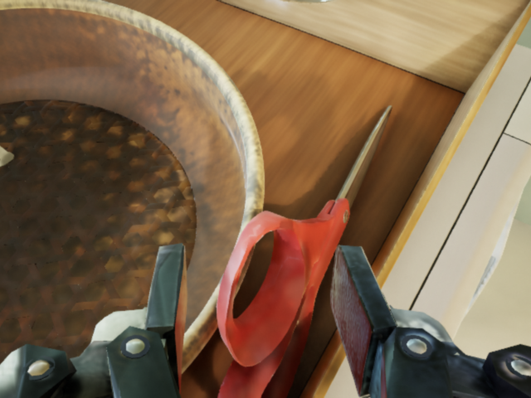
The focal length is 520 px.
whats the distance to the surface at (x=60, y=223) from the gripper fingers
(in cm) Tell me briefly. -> Around 14.2 cm to the surface at (x=60, y=223).
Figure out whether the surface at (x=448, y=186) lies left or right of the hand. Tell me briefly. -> Confirmed: right.
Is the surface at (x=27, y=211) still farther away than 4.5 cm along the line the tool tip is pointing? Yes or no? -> yes
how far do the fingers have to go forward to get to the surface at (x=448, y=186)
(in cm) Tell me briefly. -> Approximately 13.4 cm.
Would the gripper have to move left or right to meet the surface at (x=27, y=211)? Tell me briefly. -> Going by the photo, left.
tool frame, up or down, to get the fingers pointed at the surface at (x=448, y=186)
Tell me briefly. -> You'd move down.
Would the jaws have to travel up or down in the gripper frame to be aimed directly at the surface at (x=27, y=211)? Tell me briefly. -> Move down.
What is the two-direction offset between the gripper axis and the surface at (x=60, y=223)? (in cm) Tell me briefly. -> It's 9.1 cm to the left and 4.3 cm down.
